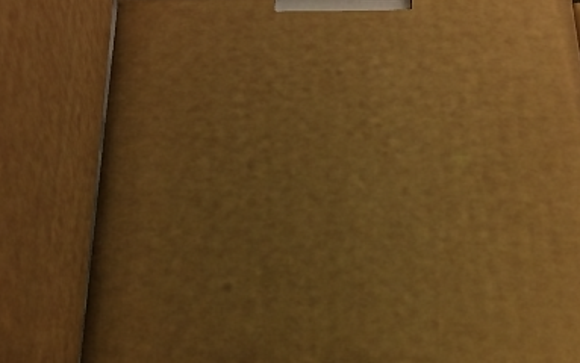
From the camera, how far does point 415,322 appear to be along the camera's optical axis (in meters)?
0.112

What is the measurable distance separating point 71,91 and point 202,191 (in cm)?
3.0

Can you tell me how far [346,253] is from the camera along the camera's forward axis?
0.117 metres

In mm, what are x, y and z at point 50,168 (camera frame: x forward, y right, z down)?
(101, -39, -2)

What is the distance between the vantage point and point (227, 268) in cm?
11.7

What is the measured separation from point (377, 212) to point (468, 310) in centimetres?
2.5

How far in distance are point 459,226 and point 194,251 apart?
2.03 inches

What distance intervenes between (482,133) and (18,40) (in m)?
0.086

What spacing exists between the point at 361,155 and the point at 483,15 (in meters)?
0.043

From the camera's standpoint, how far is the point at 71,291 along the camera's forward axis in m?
0.107

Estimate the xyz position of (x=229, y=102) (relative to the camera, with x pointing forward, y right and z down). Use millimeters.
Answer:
(130, -13, -16)

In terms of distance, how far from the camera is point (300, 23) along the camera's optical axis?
137 millimetres

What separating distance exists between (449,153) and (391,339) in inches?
1.56

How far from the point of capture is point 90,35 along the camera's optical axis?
4.80 inches

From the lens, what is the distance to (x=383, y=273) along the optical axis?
116 mm

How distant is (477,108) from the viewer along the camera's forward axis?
5.02 inches

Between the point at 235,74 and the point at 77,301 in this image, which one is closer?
the point at 77,301

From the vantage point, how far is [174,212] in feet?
0.399

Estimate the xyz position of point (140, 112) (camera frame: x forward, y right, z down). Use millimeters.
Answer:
(130, -31, -14)
